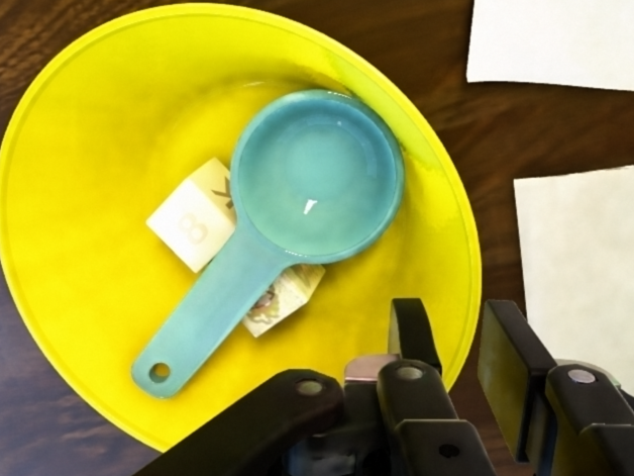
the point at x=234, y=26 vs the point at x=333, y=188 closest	point at x=234, y=26
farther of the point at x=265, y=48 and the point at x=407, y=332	point at x=265, y=48
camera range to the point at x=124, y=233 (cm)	29.7
